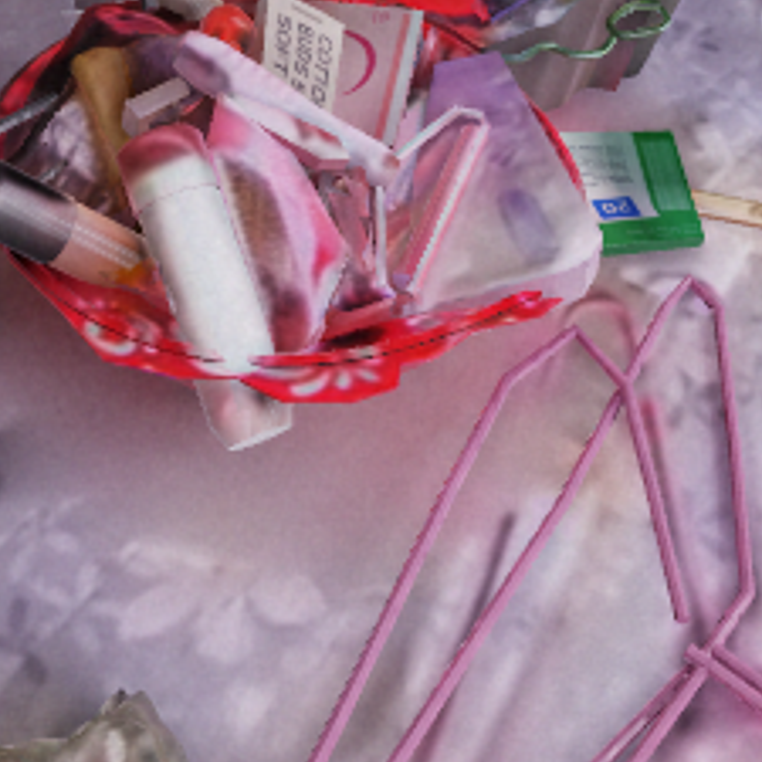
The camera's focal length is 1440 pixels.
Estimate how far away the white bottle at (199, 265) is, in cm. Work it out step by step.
Actual size ≈ 8.4 cm
Edges: (176, 193), (235, 372)
Apparent size = √((235 - 176)² + (372 - 193)²) = 188 px
Distance from the camera = focal length · actual size / apparent size = 1440 · 8.4 / 188 = 64.3 cm
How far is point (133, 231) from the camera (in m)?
0.648
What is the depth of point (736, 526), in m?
0.697
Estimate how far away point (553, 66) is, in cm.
84.2
